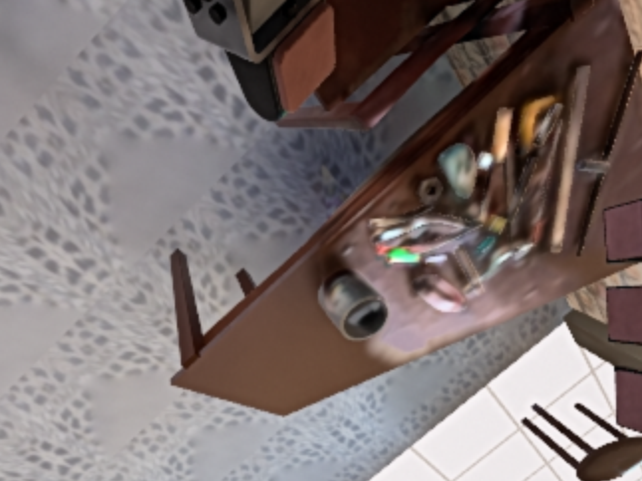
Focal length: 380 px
Give me the depth of point <293, 70>.
10.6 centimeters
what is distance of point <627, 249> to the camera
20.1 centimeters
Find the depth of point <635, 239>.
19.8 centimeters
